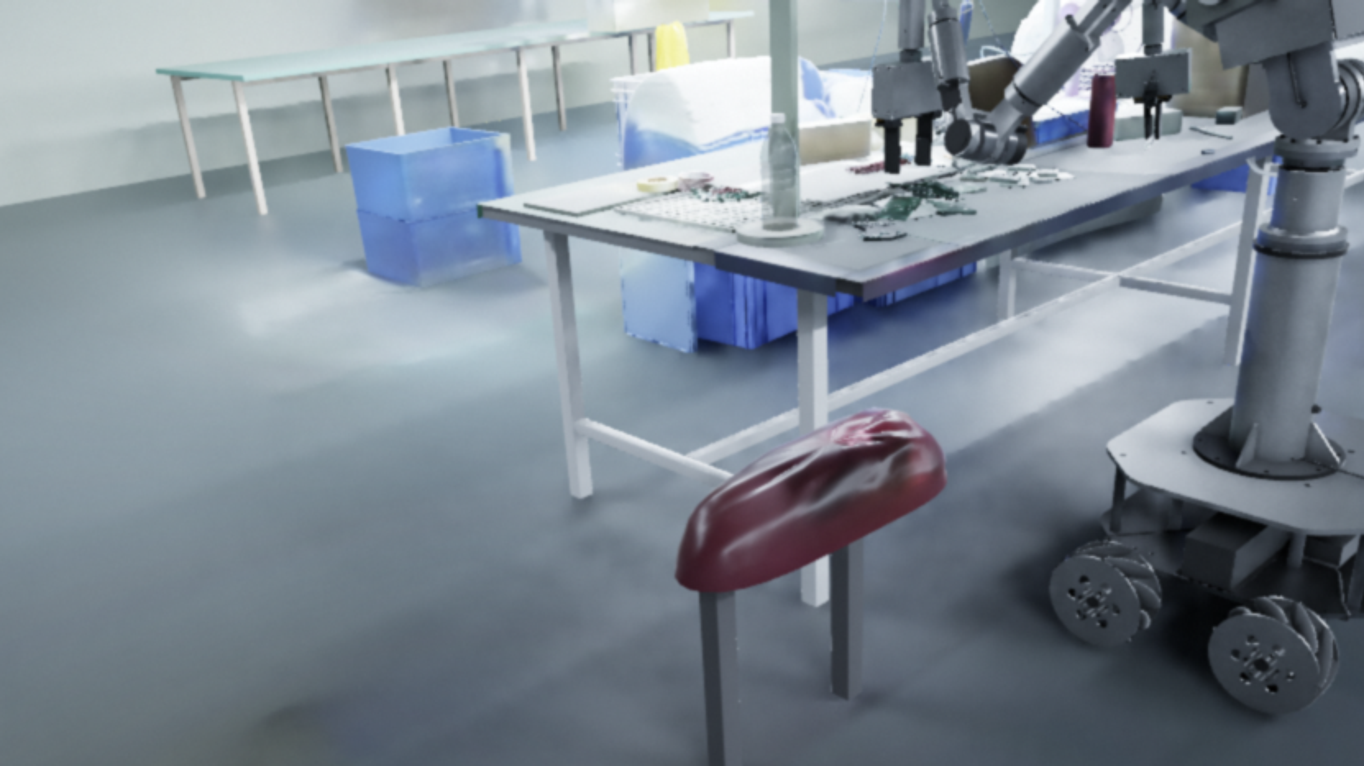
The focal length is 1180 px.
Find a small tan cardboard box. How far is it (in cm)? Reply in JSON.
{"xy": [836, 140], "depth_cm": 260.9}
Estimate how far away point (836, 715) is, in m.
2.026
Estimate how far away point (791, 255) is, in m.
1.983
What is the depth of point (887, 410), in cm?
189.4
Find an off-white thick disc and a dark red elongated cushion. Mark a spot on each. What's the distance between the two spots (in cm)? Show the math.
Off-white thick disc: at (801, 233), depth ~ 204.0 cm
Dark red elongated cushion: at (813, 520), depth ~ 165.8 cm
Gap in the image plane ~ 48.1 cm
Depth gap = 204.0 - 165.8 = 38.2 cm
Straight-line distance = sqrt(gap in the image plane**2 + depth gap**2) = sqrt(48.1**2 + 38.2**2) = 61.4 cm
